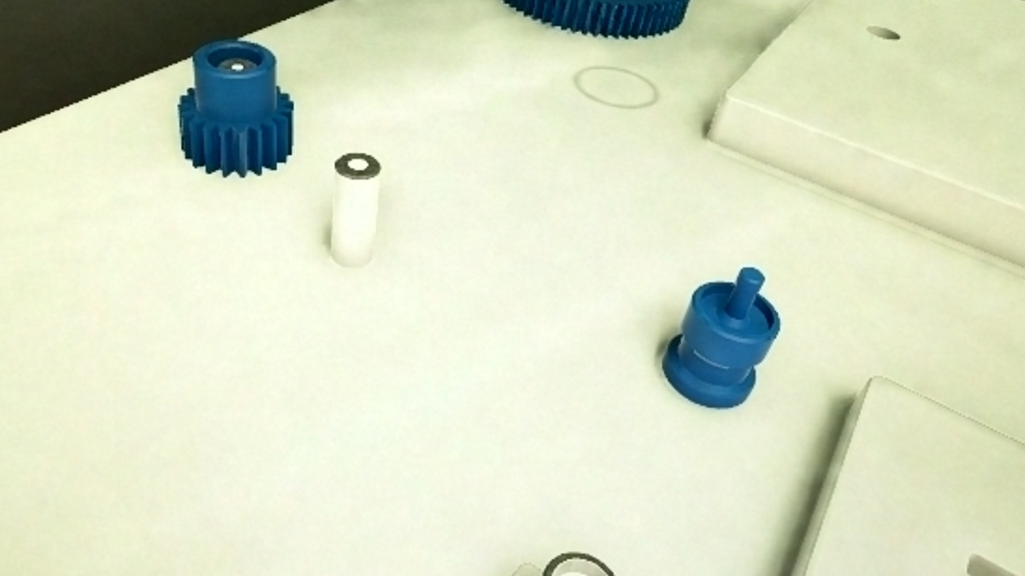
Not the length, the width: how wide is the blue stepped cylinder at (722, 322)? about 1.3 centimetres
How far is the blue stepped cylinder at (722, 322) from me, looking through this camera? about 12.6 centimetres
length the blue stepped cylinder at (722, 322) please about 2.4 centimetres
